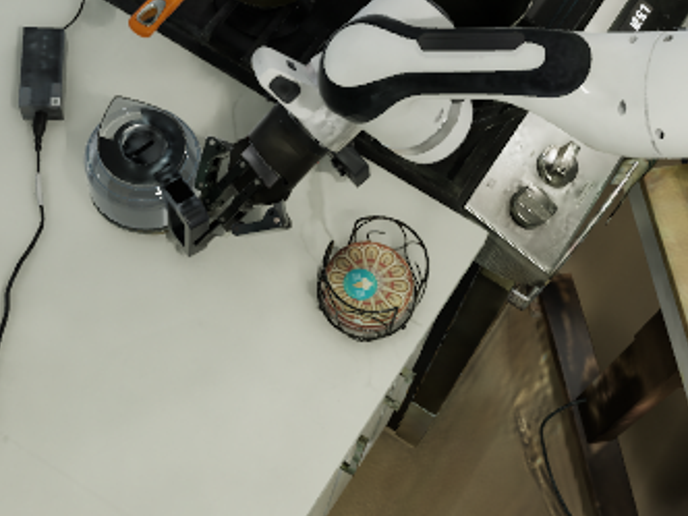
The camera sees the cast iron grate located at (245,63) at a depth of 4.8 ft.
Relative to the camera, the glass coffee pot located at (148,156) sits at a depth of 4.3 ft.
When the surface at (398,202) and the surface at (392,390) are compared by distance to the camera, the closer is the surface at (398,202).
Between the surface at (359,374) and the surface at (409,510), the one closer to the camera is the surface at (359,374).
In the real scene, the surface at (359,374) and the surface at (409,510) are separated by 3.1 ft, point to point.
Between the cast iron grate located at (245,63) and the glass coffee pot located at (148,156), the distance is 0.7 ft.
